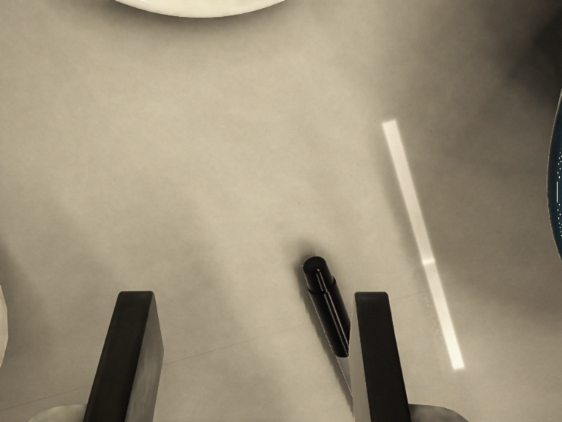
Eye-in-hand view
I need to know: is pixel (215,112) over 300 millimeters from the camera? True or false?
False.
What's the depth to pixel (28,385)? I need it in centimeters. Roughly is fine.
30 centimeters.
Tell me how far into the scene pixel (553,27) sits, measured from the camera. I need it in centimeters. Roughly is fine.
20 centimeters.
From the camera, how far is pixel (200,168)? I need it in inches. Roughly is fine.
9 inches.
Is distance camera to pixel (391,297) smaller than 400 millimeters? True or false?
True.
